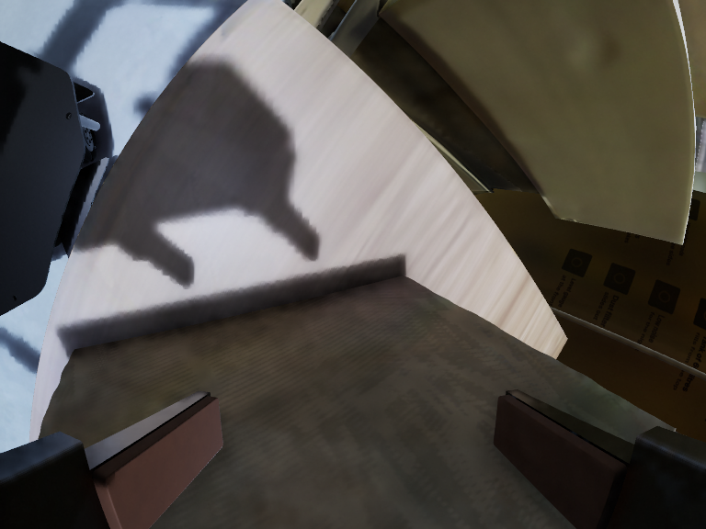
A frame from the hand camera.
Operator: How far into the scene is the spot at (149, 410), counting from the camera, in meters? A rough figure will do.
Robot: 0.10 meters.
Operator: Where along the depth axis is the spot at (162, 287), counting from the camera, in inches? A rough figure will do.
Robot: 6 inches.
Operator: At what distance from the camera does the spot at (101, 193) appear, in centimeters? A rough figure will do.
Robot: 12 centimeters.
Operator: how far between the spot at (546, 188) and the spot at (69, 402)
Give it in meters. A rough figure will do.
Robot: 0.61 meters.
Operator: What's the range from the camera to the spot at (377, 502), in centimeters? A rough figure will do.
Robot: 7 centimeters.
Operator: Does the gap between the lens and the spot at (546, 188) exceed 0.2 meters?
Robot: Yep.
